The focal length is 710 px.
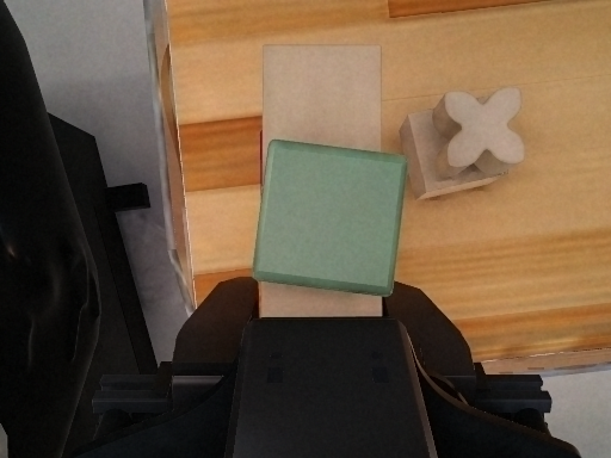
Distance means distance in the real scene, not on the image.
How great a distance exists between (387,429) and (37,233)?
42.5 centimetres

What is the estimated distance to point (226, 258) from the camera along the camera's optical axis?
277mm

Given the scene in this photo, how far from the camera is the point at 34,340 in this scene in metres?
0.418

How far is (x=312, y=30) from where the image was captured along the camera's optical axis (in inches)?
11.09

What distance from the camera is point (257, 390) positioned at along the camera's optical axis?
4.17 inches

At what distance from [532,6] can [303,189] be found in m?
0.184

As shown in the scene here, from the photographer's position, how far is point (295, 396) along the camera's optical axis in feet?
0.343

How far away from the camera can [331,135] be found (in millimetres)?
172

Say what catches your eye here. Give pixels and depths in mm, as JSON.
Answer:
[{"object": "green block", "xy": [308, 193], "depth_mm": 143}, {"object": "wooden plus-shaped block", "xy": [488, 127], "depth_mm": 221}]

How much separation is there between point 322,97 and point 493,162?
0.079 meters

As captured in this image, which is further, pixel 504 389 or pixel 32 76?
pixel 32 76

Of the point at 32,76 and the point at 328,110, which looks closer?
the point at 328,110

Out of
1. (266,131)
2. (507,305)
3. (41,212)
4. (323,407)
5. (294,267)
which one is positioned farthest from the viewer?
(41,212)

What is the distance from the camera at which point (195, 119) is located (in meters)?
0.280

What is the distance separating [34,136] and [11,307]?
188mm

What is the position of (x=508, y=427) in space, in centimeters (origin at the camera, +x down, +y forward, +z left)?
(3.8, 13.4, -3.9)

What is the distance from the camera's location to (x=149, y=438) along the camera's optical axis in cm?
13.5

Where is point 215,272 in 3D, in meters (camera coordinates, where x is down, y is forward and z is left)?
(0.017, 0.276, 0.035)
